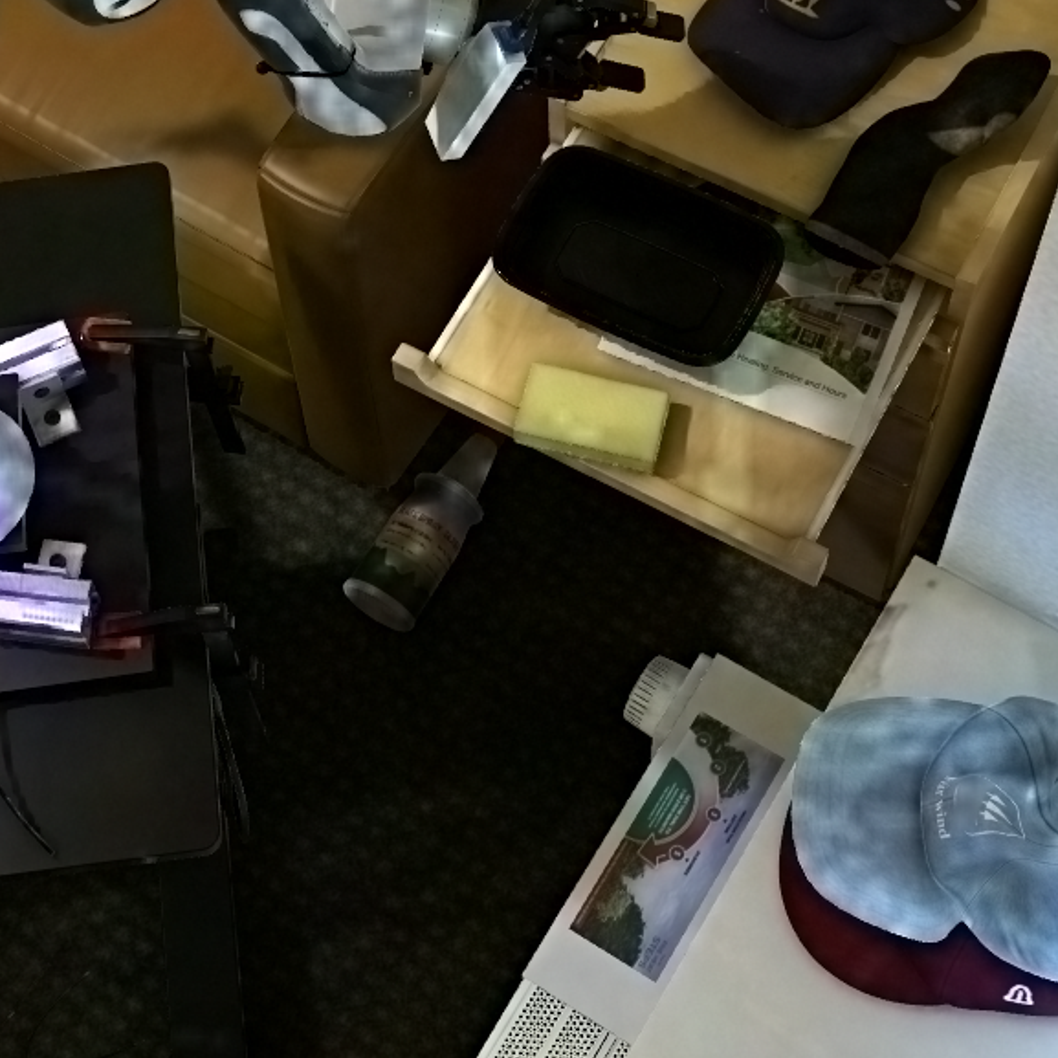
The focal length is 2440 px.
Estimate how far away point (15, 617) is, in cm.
182.6
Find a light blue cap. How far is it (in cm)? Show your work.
Location: (1027, 776)
Edge pixels: (982, 942), (1053, 702)
Size in pixels = √((1053 - 982)² + (942 - 702)²) = 250 px
True size ≈ 16.7 cm
Depth = focal length · true size / size in pixels = 2440 · 16.7 / 250 = 163.0 cm
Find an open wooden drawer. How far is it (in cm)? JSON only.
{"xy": [793, 477], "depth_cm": 195.1}
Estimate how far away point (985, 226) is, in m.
2.009
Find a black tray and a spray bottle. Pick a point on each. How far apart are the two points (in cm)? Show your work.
Black tray: at (631, 285), depth ≈ 204.2 cm
Spray bottle: at (444, 519), depth ≈ 262.9 cm
Difference in the image plane ≈ 30.4 cm
Depth difference = 262.9 - 204.2 = 58.7 cm
Straight-line distance = √(difference in the image plane² + depth difference²) = √(30.4² + 58.7²) = 66.1 cm
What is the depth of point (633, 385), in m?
1.977
